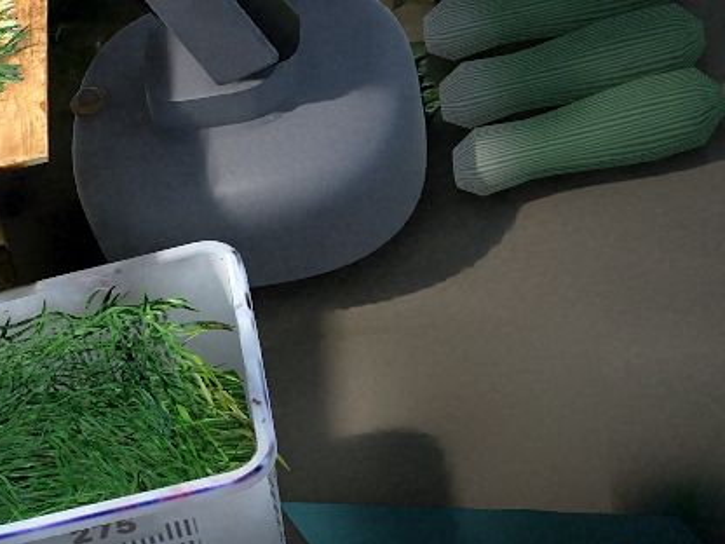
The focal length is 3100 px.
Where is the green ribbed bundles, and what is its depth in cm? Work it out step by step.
Pixel: (671, 112)
Endpoints: (441, 103), (705, 46)
Span in the image = √((705 - 441)² + (103 - 46)²) = 270 px
Physical span ≈ 44.3 cm
Depth = focal length · physical span / span in the image = 3100 · 44.3 / 270 = 508.6 cm
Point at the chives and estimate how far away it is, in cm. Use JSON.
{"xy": [67, 447], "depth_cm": 447.1}
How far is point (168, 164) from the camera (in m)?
4.90
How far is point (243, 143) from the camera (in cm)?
488.6
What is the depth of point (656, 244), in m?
4.89
